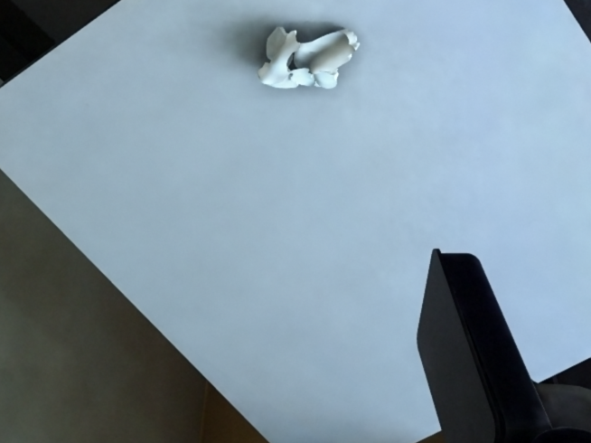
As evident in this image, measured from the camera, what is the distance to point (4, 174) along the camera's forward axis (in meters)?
0.999

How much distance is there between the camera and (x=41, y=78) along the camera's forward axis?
0.548 m

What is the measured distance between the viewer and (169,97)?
55.6 cm

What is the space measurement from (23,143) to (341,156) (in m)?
0.212

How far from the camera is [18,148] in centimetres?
57.6

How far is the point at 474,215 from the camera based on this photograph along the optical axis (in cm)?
60.4

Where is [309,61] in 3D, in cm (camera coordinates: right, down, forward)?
(0.8, -9.5, 52.5)

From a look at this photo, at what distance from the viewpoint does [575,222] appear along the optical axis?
0.606 meters

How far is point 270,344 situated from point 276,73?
232 millimetres

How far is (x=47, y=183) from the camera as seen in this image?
1.938 feet

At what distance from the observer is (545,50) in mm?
541

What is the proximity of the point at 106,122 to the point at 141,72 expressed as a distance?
0.044 metres

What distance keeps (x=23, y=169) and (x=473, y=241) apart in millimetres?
310

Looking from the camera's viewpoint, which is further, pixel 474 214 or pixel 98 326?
pixel 98 326

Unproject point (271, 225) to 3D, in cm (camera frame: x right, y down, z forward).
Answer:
(-1.7, 0.3, 60.9)

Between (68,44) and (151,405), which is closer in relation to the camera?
(68,44)

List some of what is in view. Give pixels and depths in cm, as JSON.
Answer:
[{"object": "small white side table", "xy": [185, 196], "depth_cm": 59.6}]

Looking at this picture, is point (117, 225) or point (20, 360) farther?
point (20, 360)
